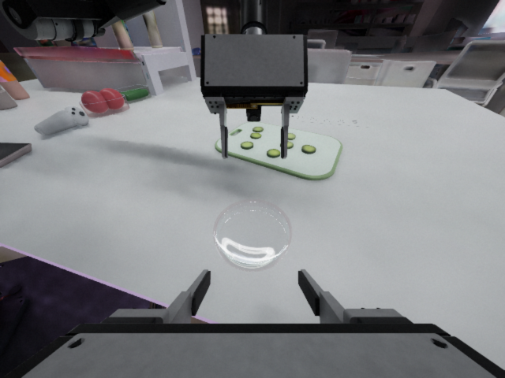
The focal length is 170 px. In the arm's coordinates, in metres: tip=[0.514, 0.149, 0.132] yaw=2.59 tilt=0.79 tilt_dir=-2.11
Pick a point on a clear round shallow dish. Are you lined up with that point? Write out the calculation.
Clear round shallow dish: at (262, 238)
Going straight down, the gripper lands at: (254, 293)
Error right in the picture ≈ 0.010 m
Error up in the picture ≈ 0.056 m
Picture right, in the arm's axes = (cos(yaw), sin(yaw)) = (cos(2.59), sin(2.59)) = (-0.852, 0.524)
Picture up, in the arm's axes = (-sin(yaw), cos(yaw)) = (-0.524, -0.852)
Move = error right × picture right + error up × picture up = 0.010 × (-0.852, 0.524) + 0.056 × (-0.524, -0.852) = (-0.038, -0.042) m
New position = tip + move = (0.514, 0.149) + (-0.038, -0.042) = (0.476, 0.107) m
Length of the move = √((-0.038)² + (-0.042)²) = 0.057 m
Lined up (within 0.02 m)? 0.057 ≥ 0.02, so no
